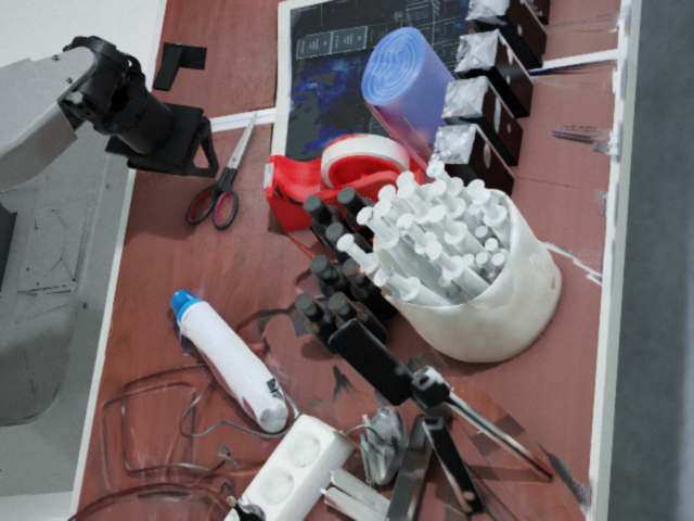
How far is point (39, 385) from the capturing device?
3244mm

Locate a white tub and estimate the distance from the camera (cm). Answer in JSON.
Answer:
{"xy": [510, 316], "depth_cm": 259.2}

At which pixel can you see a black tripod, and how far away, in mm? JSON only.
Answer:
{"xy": [436, 408], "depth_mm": 2576}

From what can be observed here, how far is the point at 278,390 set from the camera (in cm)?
272.2

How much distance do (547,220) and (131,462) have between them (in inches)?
19.85

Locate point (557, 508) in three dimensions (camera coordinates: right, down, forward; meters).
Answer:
(0.201, 0.236, 2.533)

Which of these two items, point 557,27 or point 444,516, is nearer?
point 444,516

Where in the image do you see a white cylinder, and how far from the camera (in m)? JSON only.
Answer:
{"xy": [243, 386], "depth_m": 2.719}

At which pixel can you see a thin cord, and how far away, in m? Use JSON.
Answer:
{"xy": [225, 460], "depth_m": 2.701}

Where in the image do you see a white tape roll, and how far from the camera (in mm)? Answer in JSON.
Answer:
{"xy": [361, 151], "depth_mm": 2730}

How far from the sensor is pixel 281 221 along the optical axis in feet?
9.287

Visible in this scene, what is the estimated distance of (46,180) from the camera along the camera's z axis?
3.412 m

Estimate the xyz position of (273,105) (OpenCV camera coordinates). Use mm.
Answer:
(-81, -171, 2952)

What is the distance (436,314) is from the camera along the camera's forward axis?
257.8cm

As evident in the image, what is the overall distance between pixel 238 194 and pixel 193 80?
184 millimetres

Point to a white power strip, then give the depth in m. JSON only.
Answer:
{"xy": [298, 459], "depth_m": 2.671}

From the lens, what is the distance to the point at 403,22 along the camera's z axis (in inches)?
115.10

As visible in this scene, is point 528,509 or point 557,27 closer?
point 528,509

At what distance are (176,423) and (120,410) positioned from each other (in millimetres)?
75

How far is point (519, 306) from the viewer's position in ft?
8.518

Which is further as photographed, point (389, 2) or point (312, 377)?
point (389, 2)

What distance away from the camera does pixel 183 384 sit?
2811mm

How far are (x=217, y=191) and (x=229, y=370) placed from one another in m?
0.263
